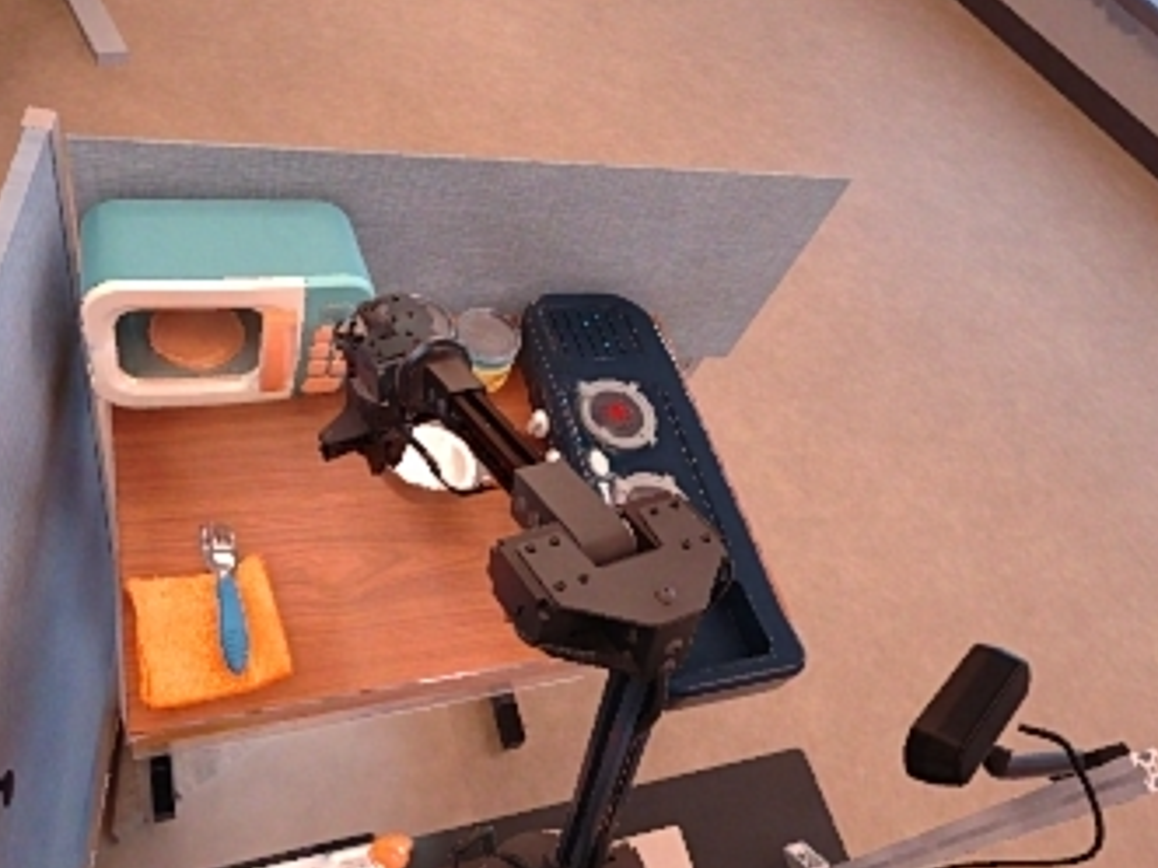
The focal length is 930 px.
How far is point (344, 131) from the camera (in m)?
2.225
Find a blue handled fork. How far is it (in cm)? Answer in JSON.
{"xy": [222, 561], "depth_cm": 75.3}
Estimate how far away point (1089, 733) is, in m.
1.840
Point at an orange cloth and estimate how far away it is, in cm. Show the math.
Pixel: (162, 645)
Edge pixels: (194, 574), (220, 699)
Apparent size = √((220 - 194)² + (699 - 574)²) = 128 px
True size ≈ 10.4 cm
Depth = focal length · true size / apparent size = 930 · 10.4 / 128 = 75.6 cm
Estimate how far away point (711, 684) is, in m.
0.777
